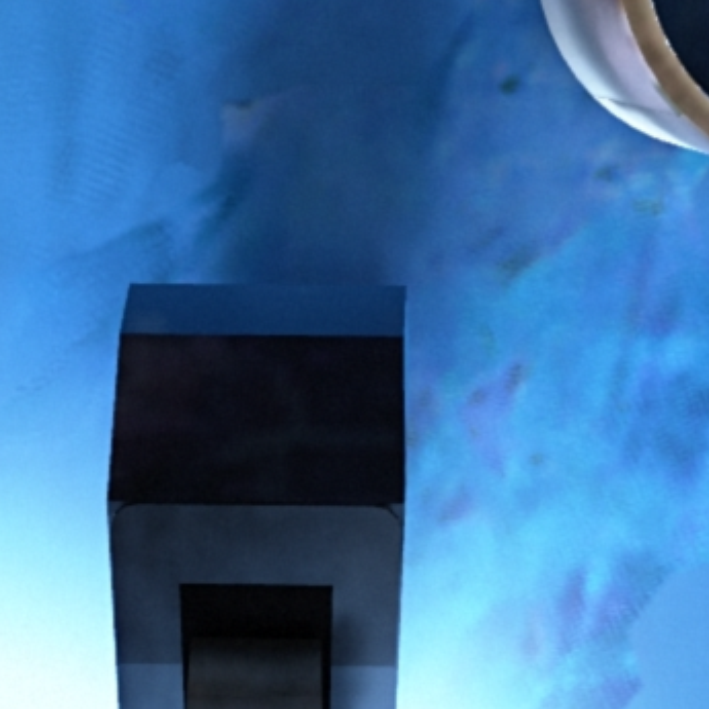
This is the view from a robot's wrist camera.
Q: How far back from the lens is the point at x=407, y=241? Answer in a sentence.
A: The image puts the point at x=407, y=241 at a depth of 8.8 inches.
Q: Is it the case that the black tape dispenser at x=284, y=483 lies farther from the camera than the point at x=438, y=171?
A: no
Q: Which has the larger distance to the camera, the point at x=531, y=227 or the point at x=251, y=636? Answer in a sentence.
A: Of the point at x=531, y=227 and the point at x=251, y=636, the one sitting further away is the point at x=531, y=227.
